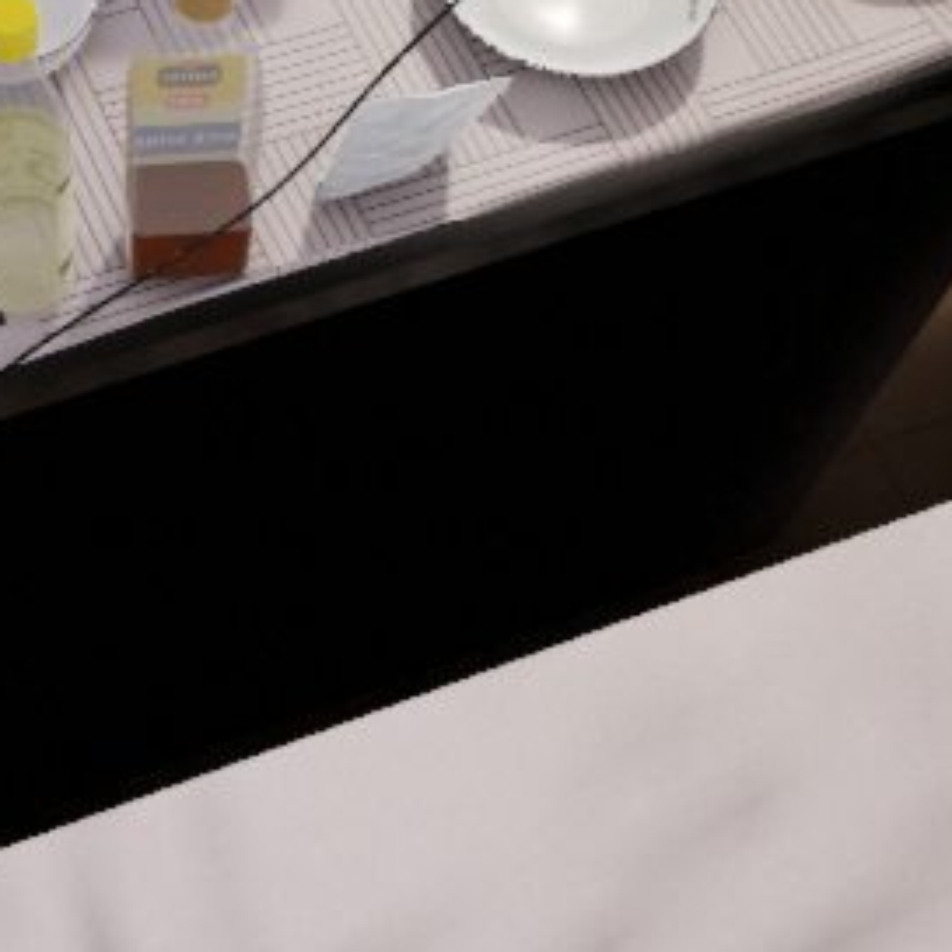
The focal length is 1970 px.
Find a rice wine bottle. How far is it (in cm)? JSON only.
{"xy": [169, 201], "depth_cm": 114.4}
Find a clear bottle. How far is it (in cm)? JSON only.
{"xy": [33, 152], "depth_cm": 106.6}
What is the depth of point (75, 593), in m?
1.488
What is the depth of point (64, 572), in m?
1.449
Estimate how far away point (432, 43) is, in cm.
132.0
